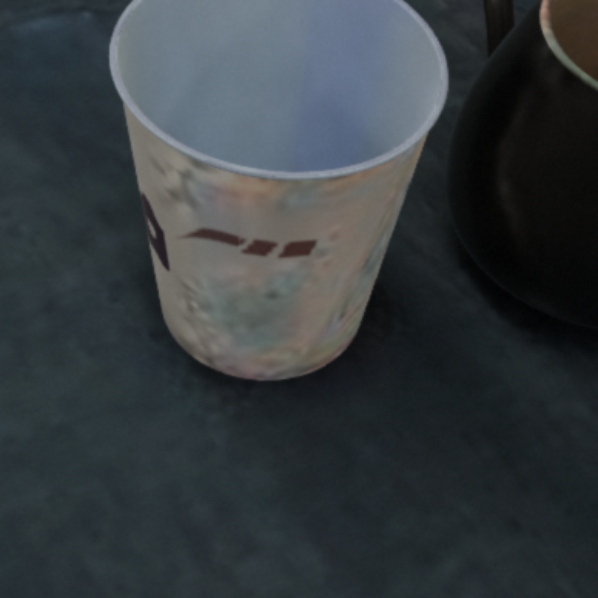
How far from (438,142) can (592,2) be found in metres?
0.064

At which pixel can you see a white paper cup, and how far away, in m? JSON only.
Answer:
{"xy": [230, 102], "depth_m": 0.321}

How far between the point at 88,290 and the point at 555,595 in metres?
0.141

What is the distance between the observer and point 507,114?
1.022 ft

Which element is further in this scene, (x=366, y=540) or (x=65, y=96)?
(x=65, y=96)

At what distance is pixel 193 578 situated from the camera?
283 mm

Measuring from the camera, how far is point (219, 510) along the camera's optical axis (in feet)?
0.966

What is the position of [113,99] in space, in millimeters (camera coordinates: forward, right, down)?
(380, -54, -59)

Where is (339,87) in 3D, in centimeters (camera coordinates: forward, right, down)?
(31.5, 1.0, -5.2)

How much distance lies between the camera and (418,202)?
36.3cm

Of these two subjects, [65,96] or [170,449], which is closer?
[170,449]

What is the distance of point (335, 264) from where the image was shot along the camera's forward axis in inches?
11.13

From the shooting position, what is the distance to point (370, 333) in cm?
33.1

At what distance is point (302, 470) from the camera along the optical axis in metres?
0.303

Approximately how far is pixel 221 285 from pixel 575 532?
0.102 meters

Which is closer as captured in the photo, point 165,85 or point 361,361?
point 165,85

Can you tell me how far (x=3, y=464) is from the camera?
0.298m

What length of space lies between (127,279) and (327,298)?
0.067 m

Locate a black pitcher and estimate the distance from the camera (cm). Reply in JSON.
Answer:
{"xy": [549, 187], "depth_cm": 30.5}
